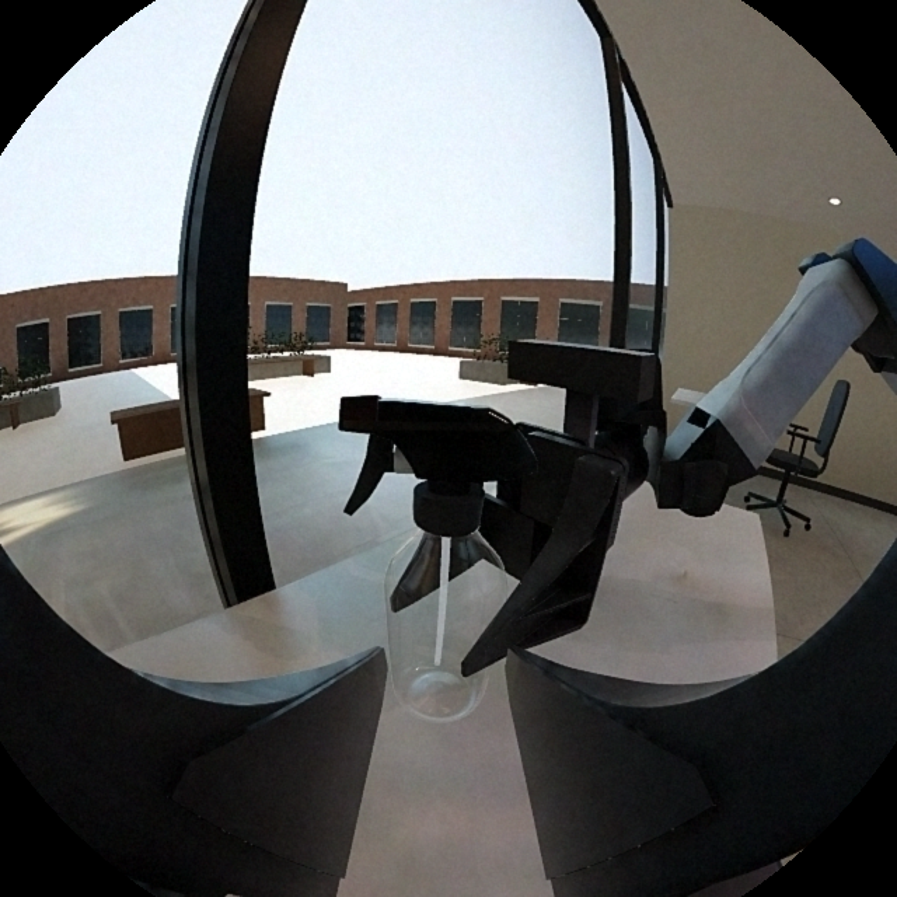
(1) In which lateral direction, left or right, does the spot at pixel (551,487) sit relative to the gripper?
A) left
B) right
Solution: B) right
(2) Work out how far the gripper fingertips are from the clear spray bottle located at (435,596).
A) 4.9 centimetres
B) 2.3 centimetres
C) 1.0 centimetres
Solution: A) 4.9 centimetres
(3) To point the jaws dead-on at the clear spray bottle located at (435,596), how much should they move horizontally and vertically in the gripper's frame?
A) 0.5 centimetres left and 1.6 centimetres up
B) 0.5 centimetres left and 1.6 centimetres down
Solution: B) 0.5 centimetres left and 1.6 centimetres down
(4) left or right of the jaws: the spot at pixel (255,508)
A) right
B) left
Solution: B) left
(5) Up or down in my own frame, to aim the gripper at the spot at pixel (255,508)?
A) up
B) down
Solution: B) down
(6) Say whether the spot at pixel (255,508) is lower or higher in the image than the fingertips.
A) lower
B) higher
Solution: B) higher
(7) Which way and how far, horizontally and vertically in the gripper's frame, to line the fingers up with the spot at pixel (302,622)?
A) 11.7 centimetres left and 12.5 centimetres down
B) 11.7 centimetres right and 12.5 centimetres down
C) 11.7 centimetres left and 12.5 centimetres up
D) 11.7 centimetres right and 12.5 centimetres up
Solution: A) 11.7 centimetres left and 12.5 centimetres down
